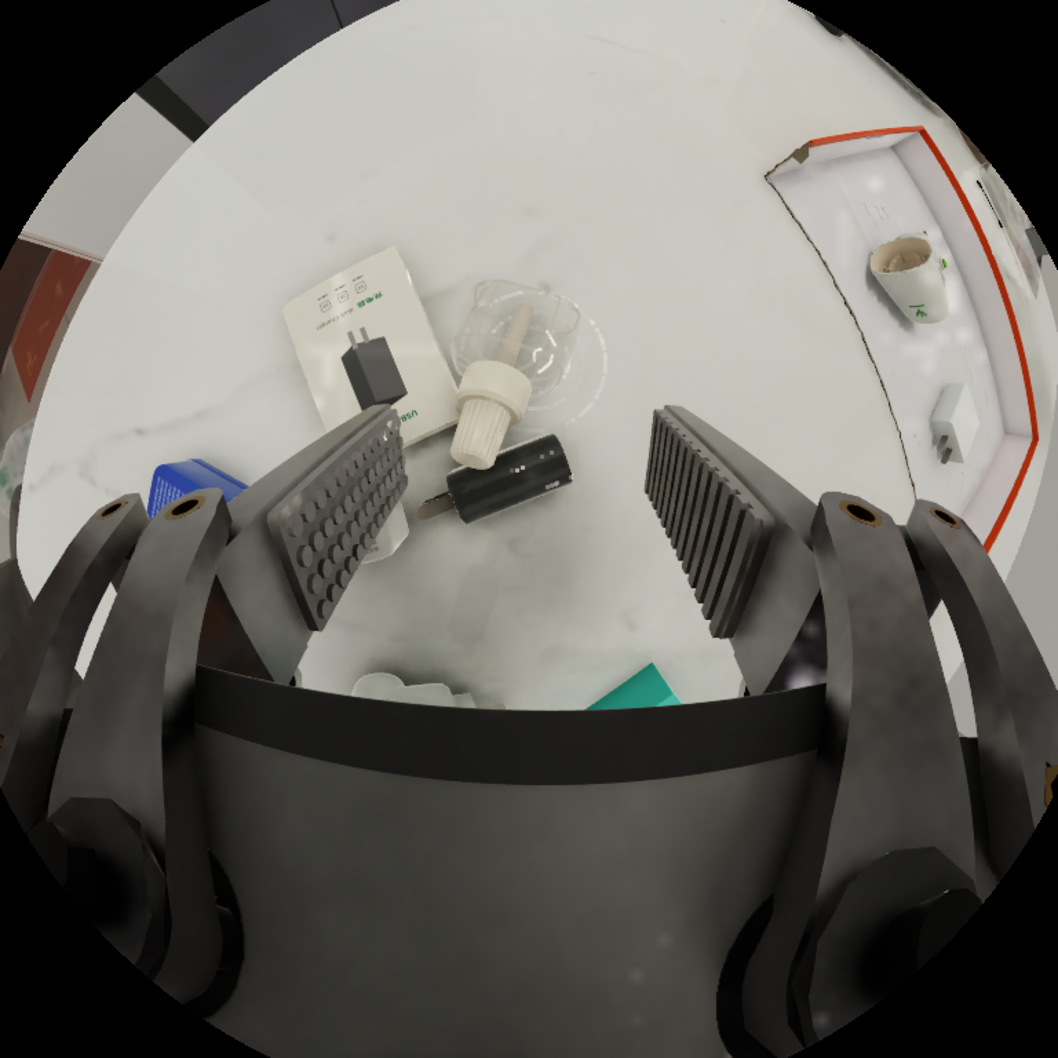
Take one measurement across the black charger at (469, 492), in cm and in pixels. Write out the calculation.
Physical size ≈ 6.0 cm
Edge pixels: (417, 513), (565, 455)
Apparent size = √((565 - 417)² + (513 - 455)²) = 159 px
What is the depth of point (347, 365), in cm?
13.6
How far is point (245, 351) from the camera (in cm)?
15.0
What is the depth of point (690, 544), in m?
0.069
